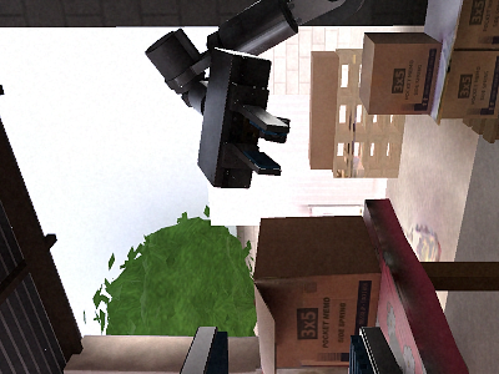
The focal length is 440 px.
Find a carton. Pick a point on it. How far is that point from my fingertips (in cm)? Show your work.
Where the fingertips would meet: pixel (288, 362), depth ≈ 13.0 cm
Carton: pixel (399, 56), depth ≈ 190.6 cm
Ahead = object depth - fingertip depth = 190.6 - 13.0 = 177.6 cm
Right of the fingertips ≈ 52.4 cm
Down from the fingertips ≈ -62.8 cm
Total distance = sqrt(ahead^2 + right^2 + down^2) = sqrt(177.6^2 + 52.4^2 + (-62.8)^2) = 195.5 cm
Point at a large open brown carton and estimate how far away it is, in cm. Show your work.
Position in the image: (307, 279)
Edges: (257, 314), (377, 311)
Apparent size = sqrt((377 - 257)^2 + (314 - 311)^2) = 120 px
Real size ≈ 30.4 cm
Distance = focal length * real size / apparent size = 440 * 30.4 / 120 = 111.5 cm
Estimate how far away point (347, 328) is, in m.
1.101
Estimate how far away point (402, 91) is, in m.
1.982
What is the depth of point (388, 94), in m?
1.988
